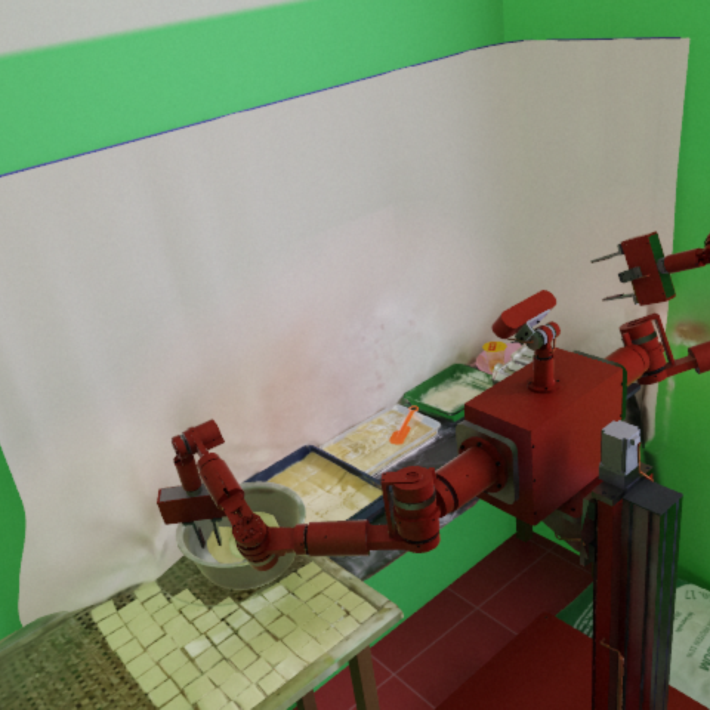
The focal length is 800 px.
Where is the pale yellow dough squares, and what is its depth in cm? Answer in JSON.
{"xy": [198, 690], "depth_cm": 154.8}
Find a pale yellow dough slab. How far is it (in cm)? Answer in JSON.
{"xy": [361, 460], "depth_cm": 214.8}
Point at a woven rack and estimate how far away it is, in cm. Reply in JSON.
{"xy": [21, 664], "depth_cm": 167.0}
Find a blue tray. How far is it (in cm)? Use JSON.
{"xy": [284, 462], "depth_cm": 216.8}
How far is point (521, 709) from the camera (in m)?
2.102
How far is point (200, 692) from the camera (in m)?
1.541
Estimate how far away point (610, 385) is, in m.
1.643
